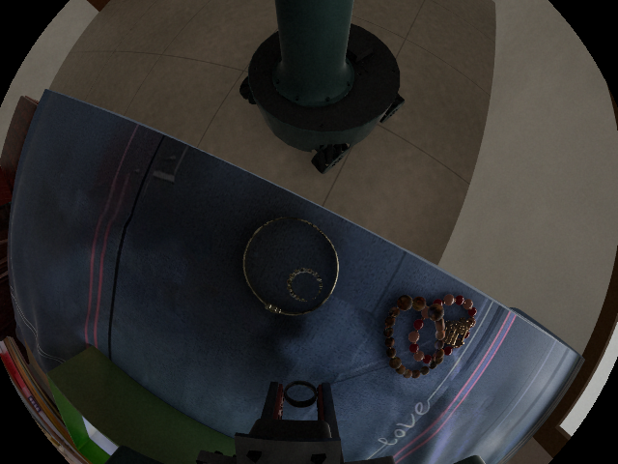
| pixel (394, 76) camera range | 58.0cm |
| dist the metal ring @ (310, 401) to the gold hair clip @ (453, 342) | 10.6cm |
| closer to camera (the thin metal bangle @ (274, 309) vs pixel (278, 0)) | the thin metal bangle @ (274, 309) |
